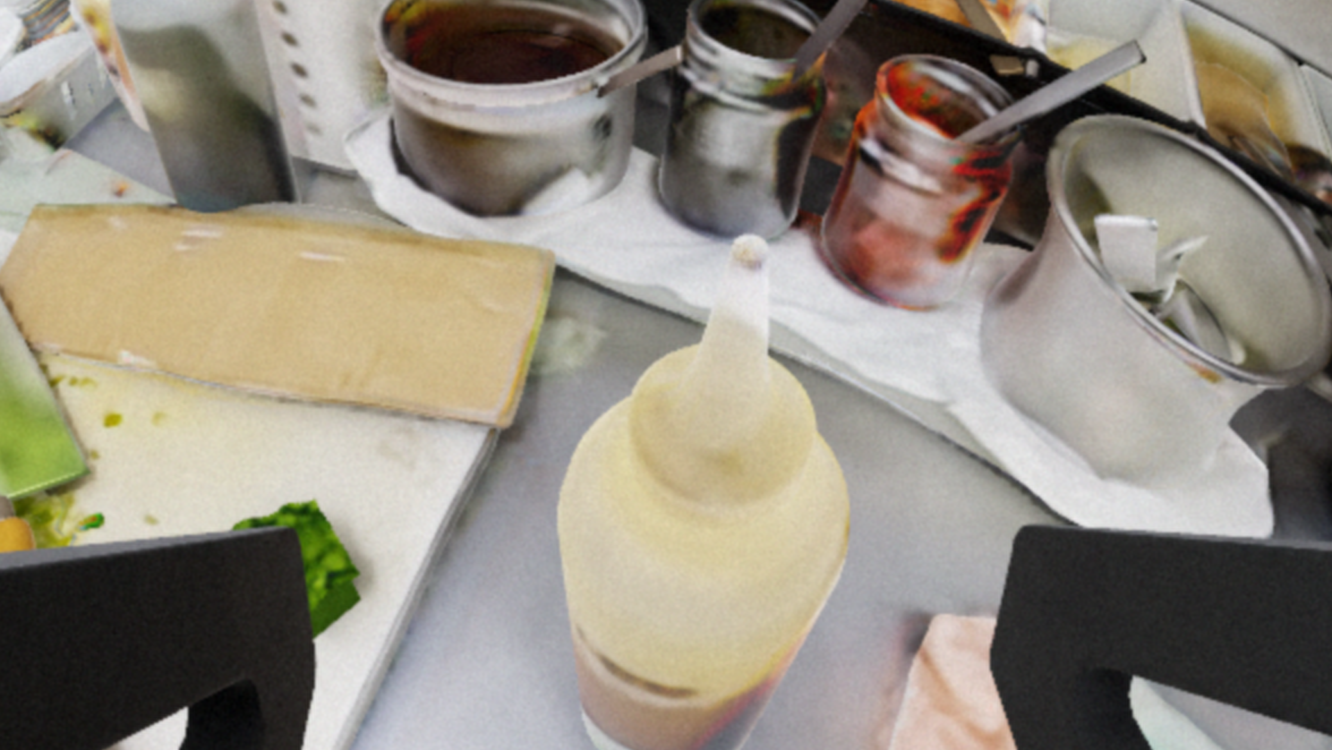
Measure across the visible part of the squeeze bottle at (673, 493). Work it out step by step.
Physical size: about 5.0 cm
Endpoints: (580, 440), (835, 586)
Size in the image = sqrt((835 - 580)^2 + (586 - 440)^2) = 294 px
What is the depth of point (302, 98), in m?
0.34
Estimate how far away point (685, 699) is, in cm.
17.1
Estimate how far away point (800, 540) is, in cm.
14.0
